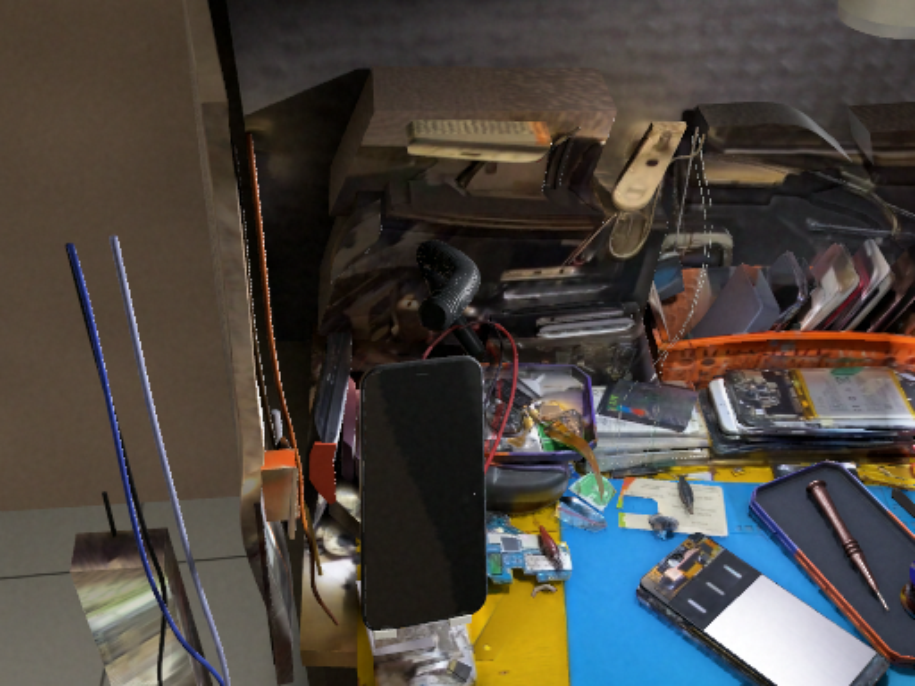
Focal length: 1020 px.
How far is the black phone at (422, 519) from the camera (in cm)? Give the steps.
Actual size ≈ 17.5 cm
Endpoints: (420, 360), (424, 623)
Apparent size = √((424 − 420)² + (623 − 360)²) = 263 px
Depth = focal length × actual size ÷ apparent size = 1020 × 17.5 ÷ 263 = 67.9 cm
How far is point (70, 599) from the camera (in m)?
1.57
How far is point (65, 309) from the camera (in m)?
1.46
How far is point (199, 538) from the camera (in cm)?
166.2
